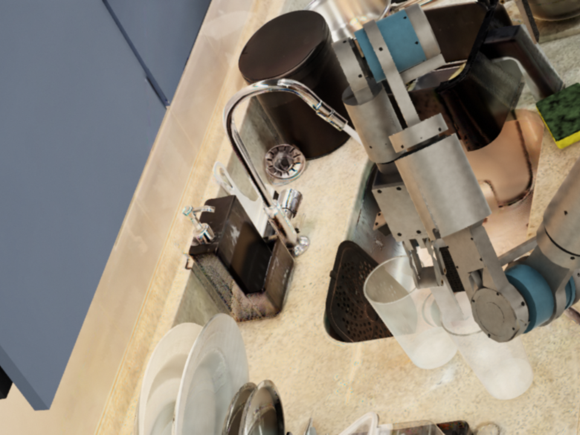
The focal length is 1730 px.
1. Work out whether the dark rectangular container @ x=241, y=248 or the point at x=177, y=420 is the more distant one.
the dark rectangular container @ x=241, y=248
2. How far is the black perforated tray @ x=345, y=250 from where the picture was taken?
250 centimeters
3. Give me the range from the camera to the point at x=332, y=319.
240 centimeters
